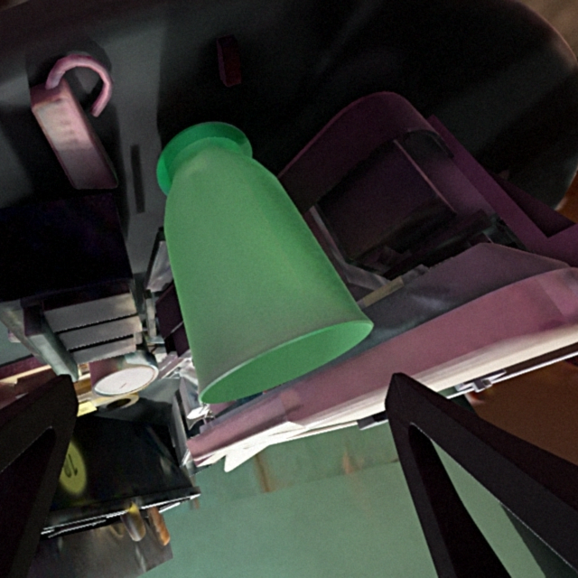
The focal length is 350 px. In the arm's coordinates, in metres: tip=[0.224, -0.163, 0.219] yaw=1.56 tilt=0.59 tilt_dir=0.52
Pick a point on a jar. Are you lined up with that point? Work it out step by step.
Jar: at (107, 368)
Where the gripper would land: (144, 129)
Gap right in the image ≈ -0.072 m
Gap up in the image ≈ -0.161 m
Image right, in the arm's axes = (cos(yaw), sin(yaw)) = (cos(1.56), sin(1.56)) = (0.011, 1.000)
Image up, in the arm's axes = (-sin(yaw), cos(yaw)) = (-1.000, 0.011)
Move = gap right × image right + gap up × image up = -0.072 × (0.011, 1.000) + (-0.161) × (-1.000, 0.011) = (0.160, -0.074) m
Target = tip + move = (0.224, -0.163) + (0.160, -0.074) = (0.384, -0.237) m
Length of the move = √(0.160² + (-0.074)²) = 0.176 m
Lined up (within 0.02 m)? 0.176 ≥ 0.02, so no
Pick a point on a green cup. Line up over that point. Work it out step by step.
Green cup: at (273, 309)
Where the gripper would land: (144, 129)
Gap right in the image ≈ 0.023 m
Gap up in the image ≈ -0.002 m
Image right, in the arm's axes = (cos(yaw), sin(yaw)) = (cos(1.56), sin(1.56)) = (0.011, 1.000)
Image up, in the arm's axes = (-sin(yaw), cos(yaw)) = (-1.000, 0.011)
Move = gap right × image right + gap up × image up = 0.023 × (0.011, 1.000) + (-0.002) × (-1.000, 0.011) = (0.002, 0.023) m
Target = tip + move = (0.224, -0.163) + (0.002, 0.023) = (0.226, -0.140) m
Length of the move = √(0.002² + 0.023²) = 0.023 m
Lined up before the move (within 0.02 m)? 0.023 ≥ 0.02, so no
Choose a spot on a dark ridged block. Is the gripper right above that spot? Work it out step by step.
Dark ridged block: at (77, 271)
Where the gripper would land: (144, 129)
Gap right in the image ≈ -0.050 m
Gap up in the image ≈ -0.033 m
Image right, in the arm's axes = (cos(yaw), sin(yaw)) = (cos(1.56), sin(1.56)) = (0.011, 1.000)
Image up, in the arm's axes = (-sin(yaw), cos(yaw)) = (-1.000, 0.011)
Move = gap right × image right + gap up × image up = -0.050 × (0.011, 1.000) + (-0.033) × (-1.000, 0.011) = (0.032, -0.050) m
Target = tip + move = (0.224, -0.163) + (0.032, -0.050) = (0.256, -0.213) m
Length of the move = √(0.032² + (-0.050)²) = 0.059 m
Lined up (within 0.02 m)? 0.059 ≥ 0.02, so no
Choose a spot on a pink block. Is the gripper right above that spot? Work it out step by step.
Pink block: at (50, 113)
Where the gripper would land: (144, 129)
Gap right in the image ≈ -0.036 m
Gap up in the image ≈ 0.026 m
Image right, in the arm's axes = (cos(yaw), sin(yaw)) = (cos(1.56), sin(1.56)) = (0.011, 1.000)
Image up, in the arm's axes = (-sin(yaw), cos(yaw)) = (-1.000, 0.011)
Move = gap right × image right + gap up × image up = -0.036 × (0.011, 1.000) + 0.026 × (-1.000, 0.011) = (-0.026, -0.036) m
Target = tip + move = (0.224, -0.163) + (-0.026, -0.036) = (0.198, -0.199) m
Length of the move = √((-0.026)² + (-0.036)²) = 0.044 m
Lined up (within 0.02 m)? 0.044 ≥ 0.02, so no
